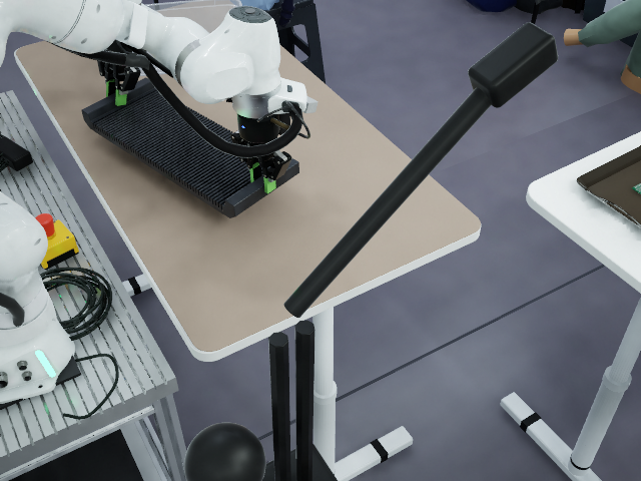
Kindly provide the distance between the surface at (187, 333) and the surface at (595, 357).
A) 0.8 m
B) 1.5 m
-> B
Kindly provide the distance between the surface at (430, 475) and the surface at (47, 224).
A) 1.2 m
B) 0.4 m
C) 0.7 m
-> A
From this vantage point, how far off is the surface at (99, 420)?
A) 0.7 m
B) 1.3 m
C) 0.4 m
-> B
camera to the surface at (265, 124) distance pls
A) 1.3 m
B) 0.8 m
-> A
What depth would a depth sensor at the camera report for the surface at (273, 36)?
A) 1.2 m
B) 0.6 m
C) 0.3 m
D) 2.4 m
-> A
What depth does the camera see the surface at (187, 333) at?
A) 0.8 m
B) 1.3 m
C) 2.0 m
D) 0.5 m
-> B
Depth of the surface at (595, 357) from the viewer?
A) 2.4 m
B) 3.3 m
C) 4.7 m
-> A
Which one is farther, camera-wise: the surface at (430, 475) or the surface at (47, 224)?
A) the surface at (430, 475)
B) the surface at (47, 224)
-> A
